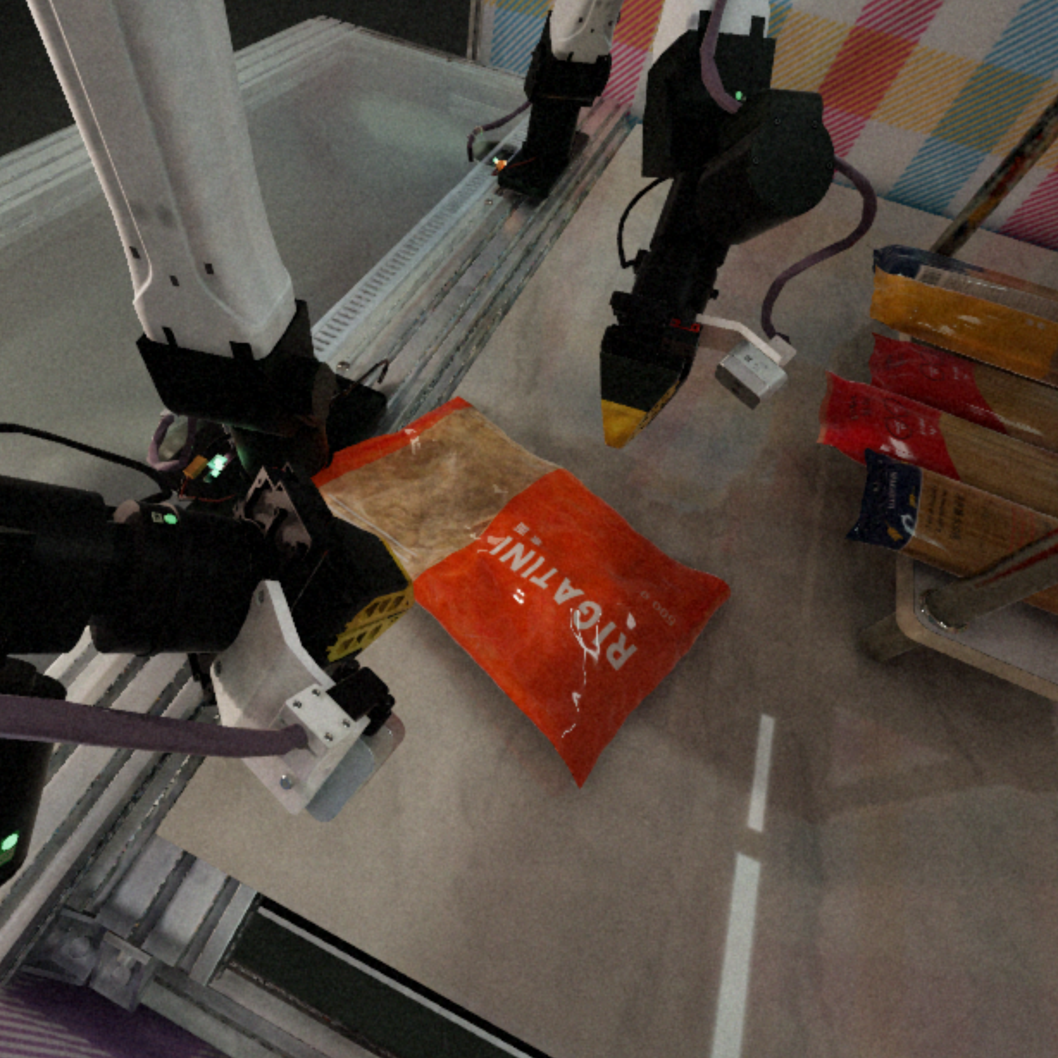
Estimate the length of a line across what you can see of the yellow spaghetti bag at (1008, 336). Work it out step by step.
Actual span: about 5.3 cm
Opposite edges: (998, 367), (1017, 310)
Span in the image = sqrt((1017 - 998)^2 + (367 - 310)^2) = 60 px
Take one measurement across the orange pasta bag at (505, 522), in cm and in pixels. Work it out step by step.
Actual span: about 27.3 cm
Opposite edges: (414, 420), (654, 687)
Span in the image = sqrt((654 - 414)^2 + (687 - 420)^2) = 359 px
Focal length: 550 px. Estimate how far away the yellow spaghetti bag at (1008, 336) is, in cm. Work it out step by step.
Distance = focal length * actual span / span in the image = 550 * 5.3 / 60 = 48.6 cm
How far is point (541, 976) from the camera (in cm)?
28.2
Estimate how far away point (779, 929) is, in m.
0.304
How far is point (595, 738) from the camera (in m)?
0.316
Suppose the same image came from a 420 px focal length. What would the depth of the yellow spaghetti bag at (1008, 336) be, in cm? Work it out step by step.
Distance = focal length * actual span / span in the image = 420 * 5.3 / 60 = 37.1 cm
